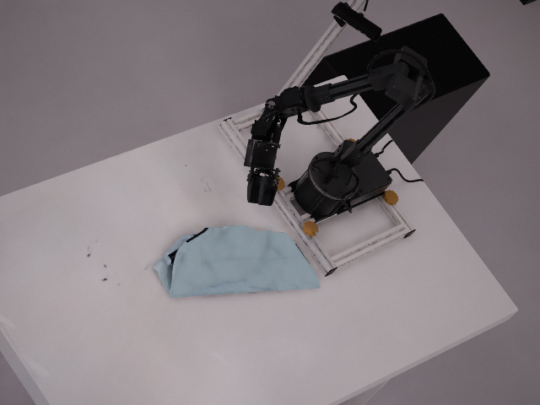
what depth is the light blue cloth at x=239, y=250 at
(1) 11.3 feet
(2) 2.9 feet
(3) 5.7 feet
(1)
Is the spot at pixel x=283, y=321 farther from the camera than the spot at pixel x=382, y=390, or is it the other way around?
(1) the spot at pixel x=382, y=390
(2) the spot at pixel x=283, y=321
(1)
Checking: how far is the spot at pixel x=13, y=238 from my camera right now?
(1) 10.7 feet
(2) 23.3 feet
(1)
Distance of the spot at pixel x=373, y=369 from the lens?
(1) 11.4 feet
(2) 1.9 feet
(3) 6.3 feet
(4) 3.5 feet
(1)
